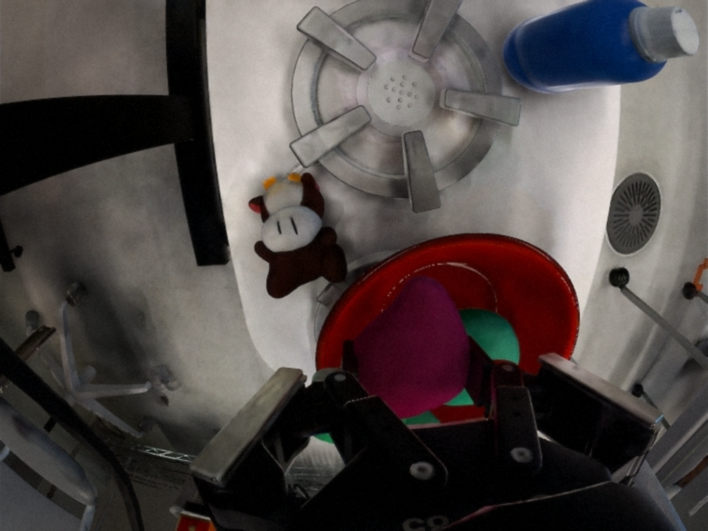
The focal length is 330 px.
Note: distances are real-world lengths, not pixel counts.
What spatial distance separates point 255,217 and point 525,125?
0.195 metres

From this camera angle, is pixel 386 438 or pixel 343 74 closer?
pixel 386 438

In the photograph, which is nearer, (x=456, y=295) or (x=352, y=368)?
(x=352, y=368)

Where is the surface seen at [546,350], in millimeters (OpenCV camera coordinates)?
(127, 56, 187)

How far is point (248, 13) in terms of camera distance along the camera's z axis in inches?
6.26

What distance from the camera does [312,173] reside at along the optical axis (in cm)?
20.6

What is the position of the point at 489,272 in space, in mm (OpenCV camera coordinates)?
(87, 4, 199)

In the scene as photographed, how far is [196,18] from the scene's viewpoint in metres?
0.424

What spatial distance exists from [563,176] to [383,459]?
0.224m

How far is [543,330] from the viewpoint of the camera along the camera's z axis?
0.617 ft

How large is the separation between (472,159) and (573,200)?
0.313 feet

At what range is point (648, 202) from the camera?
61.2 centimetres

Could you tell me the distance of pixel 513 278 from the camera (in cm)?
19.1

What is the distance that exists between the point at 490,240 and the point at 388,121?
0.302 ft

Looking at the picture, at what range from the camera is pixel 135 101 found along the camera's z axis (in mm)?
333

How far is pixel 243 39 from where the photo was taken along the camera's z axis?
0.167 m

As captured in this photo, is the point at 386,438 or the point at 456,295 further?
the point at 456,295

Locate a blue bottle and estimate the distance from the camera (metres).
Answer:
(610,58), 0.088 metres
